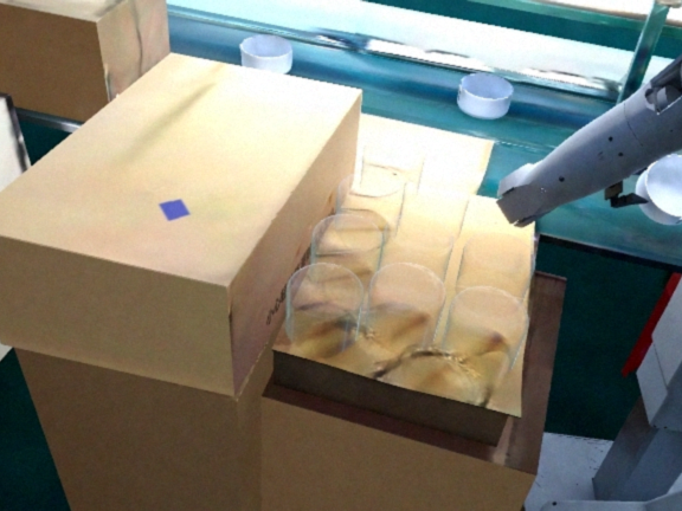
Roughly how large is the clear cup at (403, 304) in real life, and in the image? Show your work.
Physical size ≈ 19.4 cm
Endpoints: (392, 352), (414, 263)
Size in pixels = √((414 − 392)² + (352 − 263)²) = 92 px
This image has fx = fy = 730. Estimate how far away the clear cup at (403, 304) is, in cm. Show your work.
Depth = focal length × physical size / size in pixels = 730 × 19.4 / 92 = 153.9 cm
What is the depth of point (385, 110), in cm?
230.0
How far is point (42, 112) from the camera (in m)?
2.15
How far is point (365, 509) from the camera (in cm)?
176.4
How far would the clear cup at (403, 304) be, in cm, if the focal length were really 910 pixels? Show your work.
Depth = focal length × physical size / size in pixels = 910 × 19.4 / 92 = 191.9 cm
